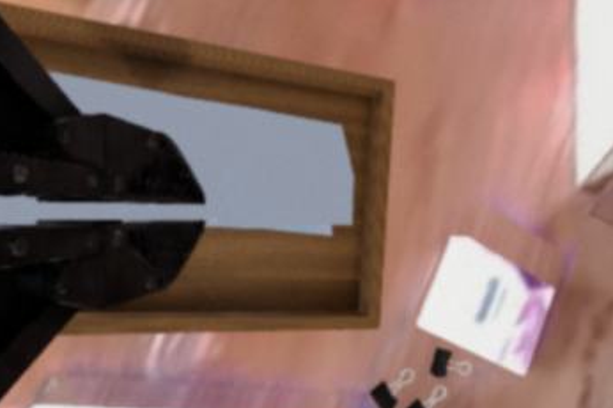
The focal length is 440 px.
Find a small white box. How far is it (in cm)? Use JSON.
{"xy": [489, 300], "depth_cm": 32.3}
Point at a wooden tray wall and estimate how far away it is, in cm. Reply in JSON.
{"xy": [59, 22], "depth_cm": 22.1}
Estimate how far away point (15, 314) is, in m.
0.107
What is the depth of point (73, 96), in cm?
19.6
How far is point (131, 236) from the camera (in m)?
0.142
